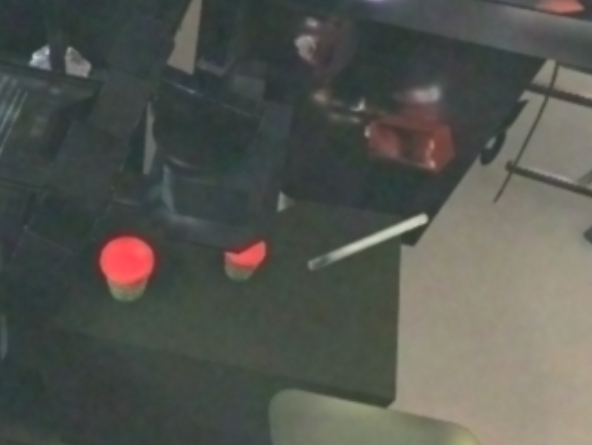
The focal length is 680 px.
**How much farther from the viewer is the spot at pixel (x=347, y=35) than the spot at pixel (x=113, y=113)? Use a full sentence.**
Measured from the camera, the spot at pixel (x=347, y=35) sits behind the spot at pixel (x=113, y=113) by 76.2 centimeters.

**How much farther from the viewer is the spot at pixel (x=6, y=102) than the spot at pixel (x=88, y=187)? Use a full sentence.**
Measured from the camera, the spot at pixel (x=6, y=102) sits behind the spot at pixel (x=88, y=187) by 37.9 centimeters.

**How much farther from the viewer is the spot at pixel (x=133, y=266) than the spot at pixel (x=111, y=153)? Use a full sentence.**
Measured from the camera, the spot at pixel (x=133, y=266) sits behind the spot at pixel (x=111, y=153) by 39.8 centimeters.

